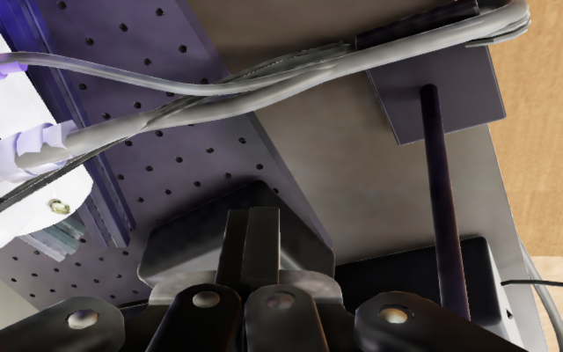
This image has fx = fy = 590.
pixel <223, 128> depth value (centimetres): 39
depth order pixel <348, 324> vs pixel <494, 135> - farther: pixel <494, 135>
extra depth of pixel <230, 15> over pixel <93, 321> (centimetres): 25
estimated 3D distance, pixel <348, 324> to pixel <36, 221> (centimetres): 34
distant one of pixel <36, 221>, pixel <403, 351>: pixel <36, 221>
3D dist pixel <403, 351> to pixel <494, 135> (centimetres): 136
